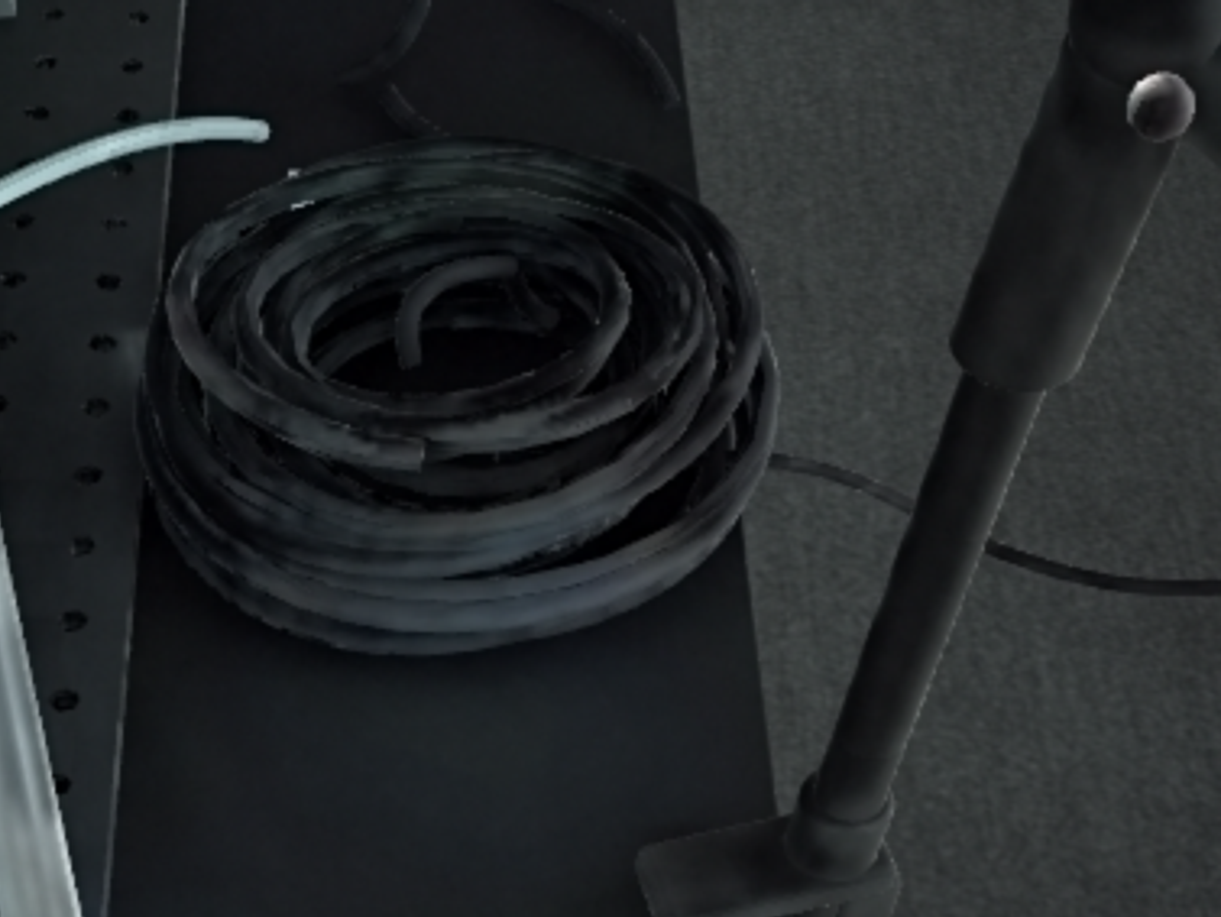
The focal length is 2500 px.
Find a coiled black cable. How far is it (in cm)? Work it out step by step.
Position in the image: (377, 555)
Opposite edges: (139, 452), (767, 333)
Apparent size = sqrt((767 - 139)**2 + (452 - 333)**2) = 639 px
True size ~ 16.1 cm
Depth = focal length * true size / apparent size = 2500 * 16.1 / 639 = 63.0 cm
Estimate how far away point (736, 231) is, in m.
2.101
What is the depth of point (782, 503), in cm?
188.2
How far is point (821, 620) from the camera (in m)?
1.803
